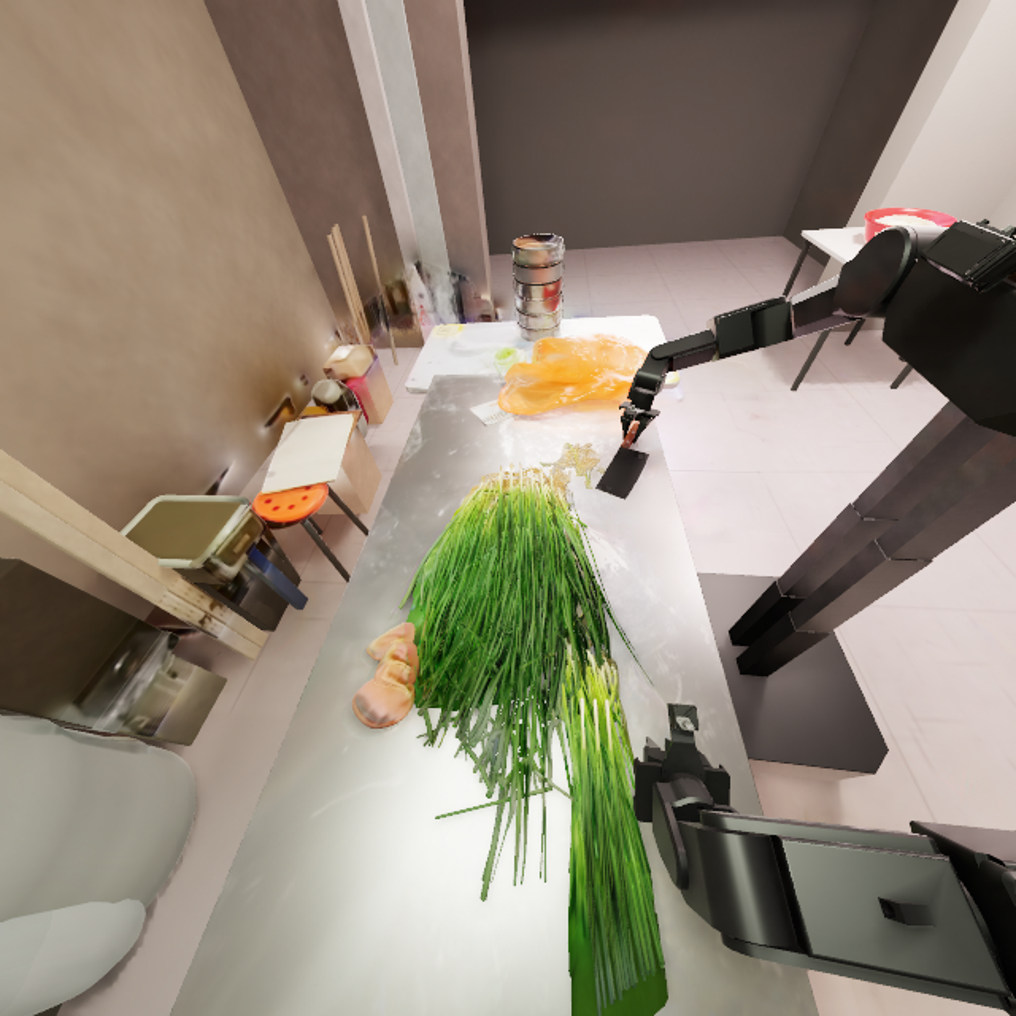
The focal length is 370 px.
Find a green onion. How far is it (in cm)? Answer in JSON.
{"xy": [613, 775], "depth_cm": 57.2}
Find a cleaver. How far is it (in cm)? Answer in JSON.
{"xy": [619, 469], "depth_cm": 102.8}
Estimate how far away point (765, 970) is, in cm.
45.7
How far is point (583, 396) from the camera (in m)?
1.156
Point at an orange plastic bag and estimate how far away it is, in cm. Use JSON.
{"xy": [586, 365], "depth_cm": 117.7}
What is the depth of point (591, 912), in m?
0.481
